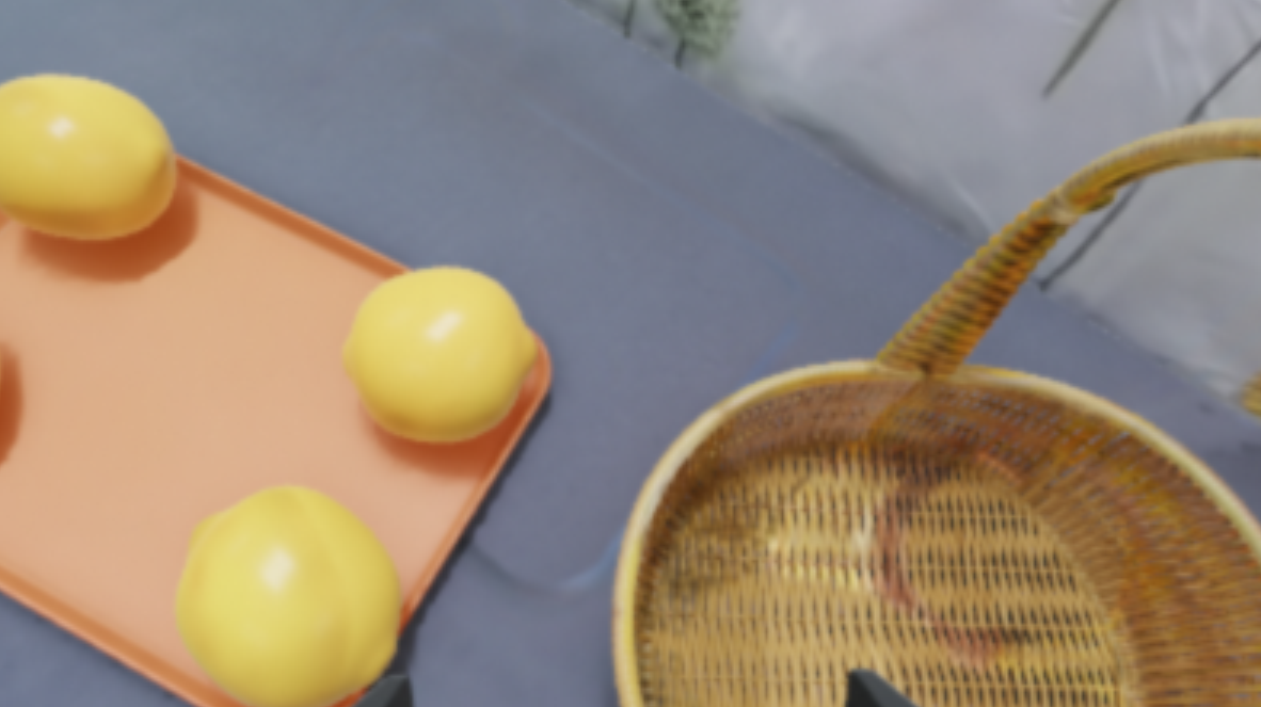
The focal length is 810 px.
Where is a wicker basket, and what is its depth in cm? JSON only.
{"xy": [936, 347], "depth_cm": 32.0}
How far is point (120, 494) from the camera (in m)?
0.366
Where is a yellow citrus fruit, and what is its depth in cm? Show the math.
Location: (436, 331)
Edges: (397, 276), (482, 433)
Span in pixels = √((482 − 397)² + (433 − 276)²) = 179 px
Actual span ≈ 7.6 cm
Depth = focal length × actual span / span in pixels = 810 × 7.6 / 179 = 34.4 cm
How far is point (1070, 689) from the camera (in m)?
0.359
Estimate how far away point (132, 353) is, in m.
0.396
